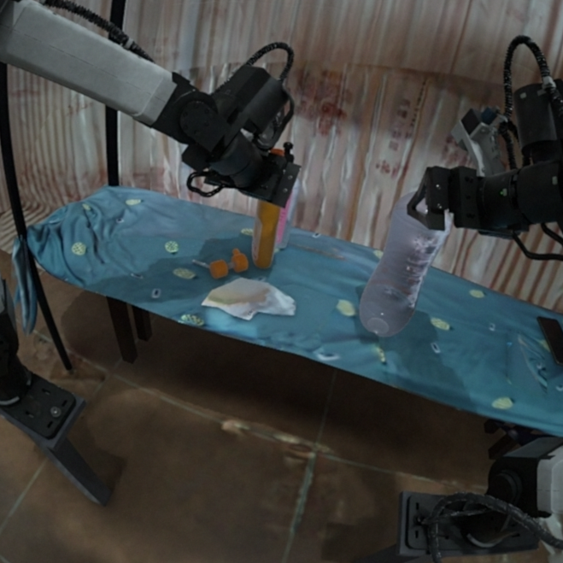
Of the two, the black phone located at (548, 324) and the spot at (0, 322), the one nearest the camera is the spot at (0, 322).
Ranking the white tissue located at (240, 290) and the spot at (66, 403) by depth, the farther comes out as the white tissue located at (240, 290).
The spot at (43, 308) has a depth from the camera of 72 centimeters.
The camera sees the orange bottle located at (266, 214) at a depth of 59 centimeters.
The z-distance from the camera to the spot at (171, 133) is 30 centimeters.
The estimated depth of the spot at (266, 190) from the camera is 45 centimeters.
